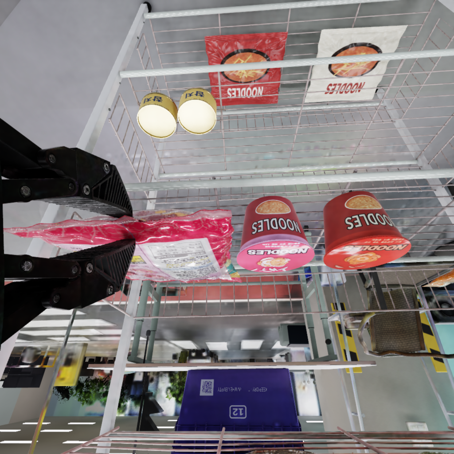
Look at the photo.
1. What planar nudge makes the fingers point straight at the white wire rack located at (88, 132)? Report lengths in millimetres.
Move 122 millimeters left and 136 millimeters up.
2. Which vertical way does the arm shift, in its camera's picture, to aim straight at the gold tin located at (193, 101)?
Up in the wrist-cam view.
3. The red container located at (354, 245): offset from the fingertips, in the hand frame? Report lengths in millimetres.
To get to the red container located at (354, 245): 218 millimeters right, 19 millimeters down and 85 millimeters forward.
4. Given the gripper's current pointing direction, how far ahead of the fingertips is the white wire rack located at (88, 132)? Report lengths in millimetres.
The white wire rack located at (88, 132) is 136 millimeters ahead.
